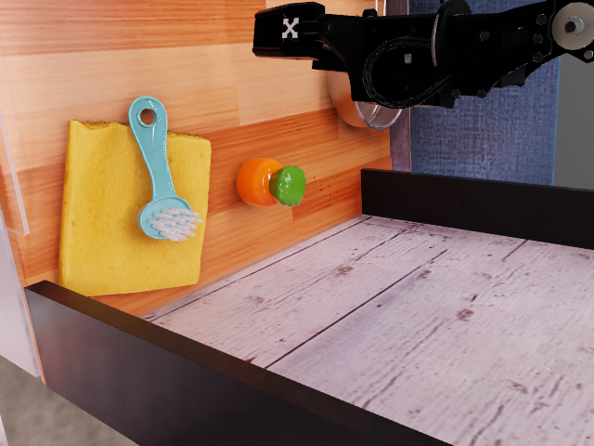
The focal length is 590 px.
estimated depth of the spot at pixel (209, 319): 403 millimetres
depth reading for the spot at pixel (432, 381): 311 millimetres
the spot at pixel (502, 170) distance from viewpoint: 567 millimetres
